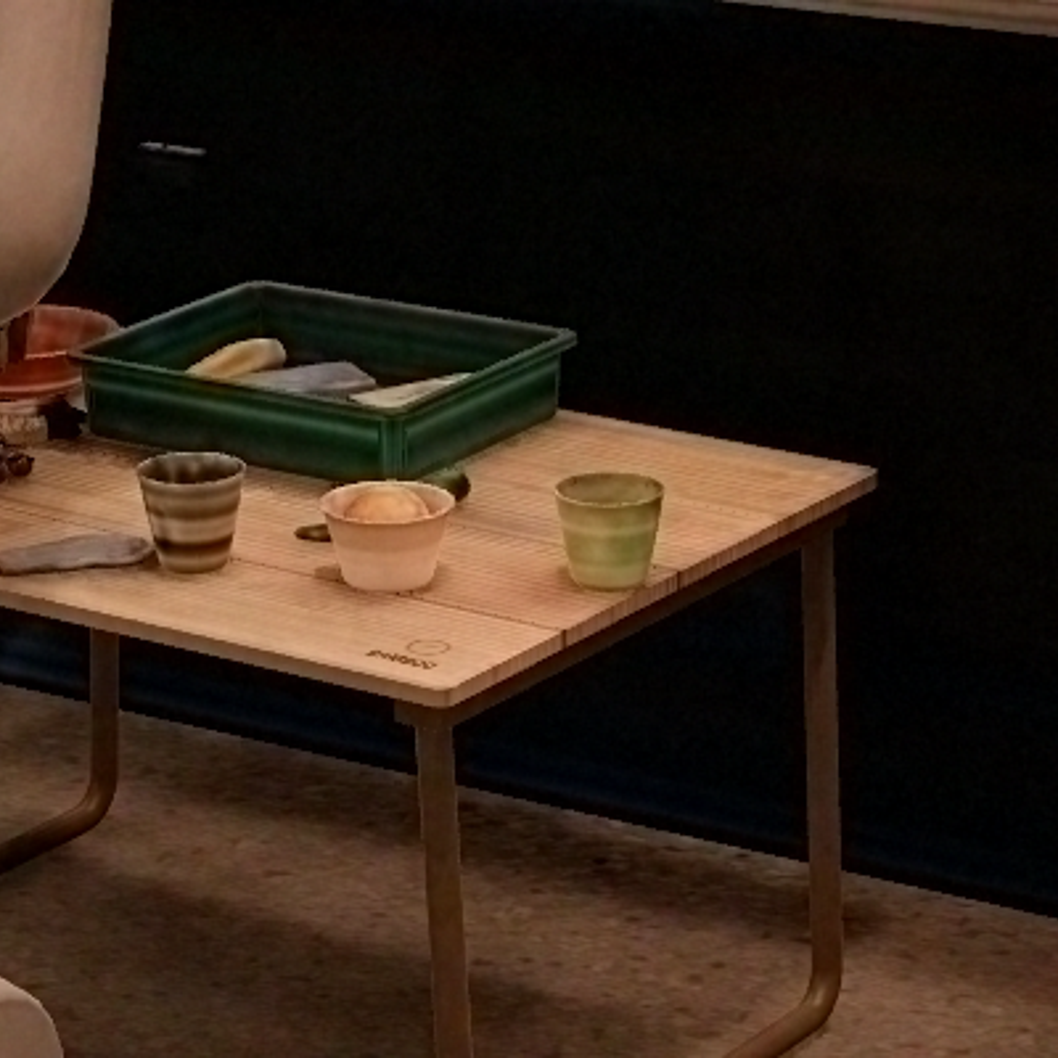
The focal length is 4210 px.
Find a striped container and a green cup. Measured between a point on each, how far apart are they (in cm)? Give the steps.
Striped container: pixel (186, 522), depth: about 301.1 cm
Green cup: pixel (596, 527), depth: about 295.4 cm
Offset across the image: about 29.0 cm
Depth offset = 301.1 - 295.4 = 5.7 cm
Total distance = sqrt(offset across the image^2 + depth offset^2) = sqrt(29.0^2 + 5.7^2) = 29.6 cm
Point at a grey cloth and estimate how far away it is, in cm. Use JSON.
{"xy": [128, 546], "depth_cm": 307.6}
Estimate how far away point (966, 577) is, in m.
3.50
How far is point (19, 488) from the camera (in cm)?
324.4
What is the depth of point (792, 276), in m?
3.52
